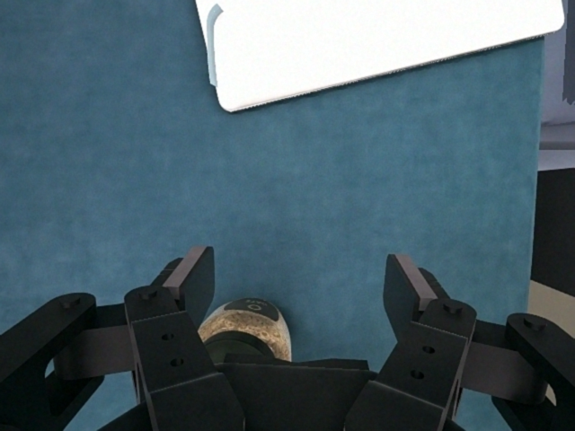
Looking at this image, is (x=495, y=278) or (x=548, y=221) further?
(x=548, y=221)

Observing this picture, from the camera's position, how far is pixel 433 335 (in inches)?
3.34

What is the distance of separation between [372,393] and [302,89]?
0.324 metres

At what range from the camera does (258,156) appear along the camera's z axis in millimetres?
371

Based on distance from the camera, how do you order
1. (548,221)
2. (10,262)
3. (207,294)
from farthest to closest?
(548,221) → (10,262) → (207,294)

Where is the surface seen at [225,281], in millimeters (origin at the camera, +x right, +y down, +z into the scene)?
(-59, 63, 380)

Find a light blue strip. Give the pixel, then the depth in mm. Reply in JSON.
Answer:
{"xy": [209, 20], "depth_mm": 343}

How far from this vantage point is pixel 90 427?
39.6 cm

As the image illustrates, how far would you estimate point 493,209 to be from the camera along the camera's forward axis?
0.361m

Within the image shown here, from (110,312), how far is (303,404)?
0.063 metres

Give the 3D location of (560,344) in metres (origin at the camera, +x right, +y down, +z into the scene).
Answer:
(0.063, 0.030, 0.092)

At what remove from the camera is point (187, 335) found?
82 mm

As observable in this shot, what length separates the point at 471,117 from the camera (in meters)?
0.358

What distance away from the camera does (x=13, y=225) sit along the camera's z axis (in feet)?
1.275

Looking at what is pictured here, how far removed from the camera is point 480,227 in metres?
0.363

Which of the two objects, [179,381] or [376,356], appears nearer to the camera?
[179,381]

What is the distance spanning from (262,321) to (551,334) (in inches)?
9.42

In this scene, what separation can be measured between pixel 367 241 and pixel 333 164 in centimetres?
7.7
